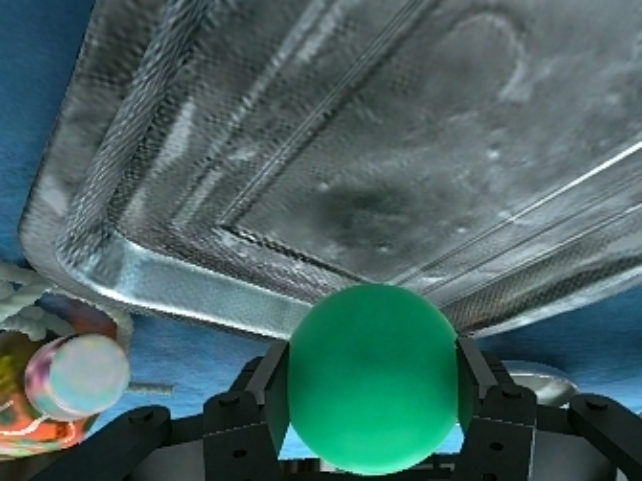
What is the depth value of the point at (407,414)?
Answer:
The depth is 12.5 cm.
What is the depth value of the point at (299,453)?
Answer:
The depth is 58.9 cm.
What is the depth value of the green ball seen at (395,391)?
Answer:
The depth is 12.5 cm.
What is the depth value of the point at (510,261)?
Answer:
The depth is 19.0 cm.
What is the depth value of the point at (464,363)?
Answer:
The depth is 12.5 cm.
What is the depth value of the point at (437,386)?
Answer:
The depth is 12.8 cm.
